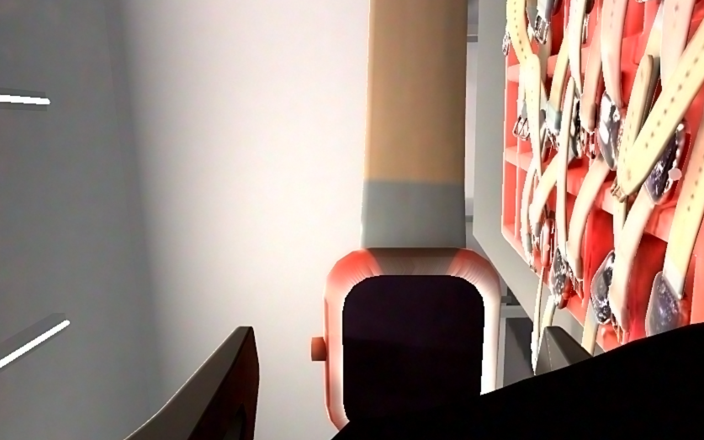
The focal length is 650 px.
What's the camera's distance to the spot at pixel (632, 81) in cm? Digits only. 38.0
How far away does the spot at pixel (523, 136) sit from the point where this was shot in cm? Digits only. 53.9
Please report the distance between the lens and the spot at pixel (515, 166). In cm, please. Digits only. 70.5
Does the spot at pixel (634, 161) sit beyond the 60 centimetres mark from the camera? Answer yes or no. No
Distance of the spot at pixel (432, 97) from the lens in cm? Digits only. 13.4
